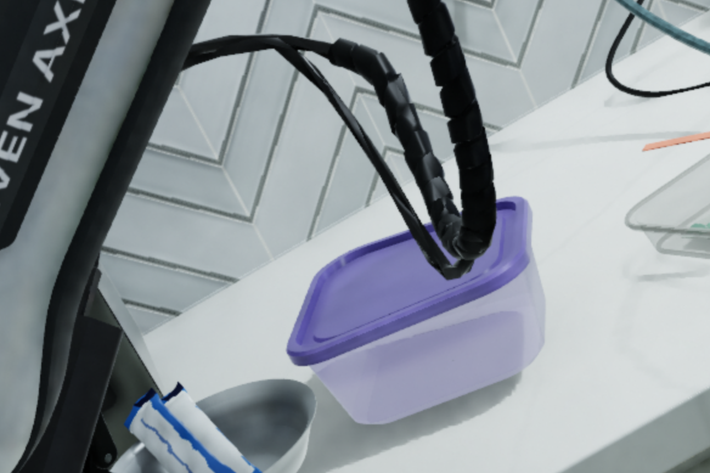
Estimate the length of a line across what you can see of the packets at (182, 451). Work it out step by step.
True size ≈ 3.9 cm
Endpoints: (164, 468), (213, 424)
Apparent size = √((213 - 164)² + (468 - 424)²) = 66 px
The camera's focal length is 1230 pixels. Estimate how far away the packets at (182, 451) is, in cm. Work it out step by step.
Depth = focal length · true size / apparent size = 1230 · 3.9 / 66 = 72.7 cm
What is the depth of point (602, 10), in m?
1.19
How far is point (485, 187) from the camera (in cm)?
37.4
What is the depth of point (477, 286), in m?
0.69
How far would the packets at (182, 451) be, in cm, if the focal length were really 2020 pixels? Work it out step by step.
Depth = focal length · true size / apparent size = 2020 · 3.9 / 66 = 119.4 cm
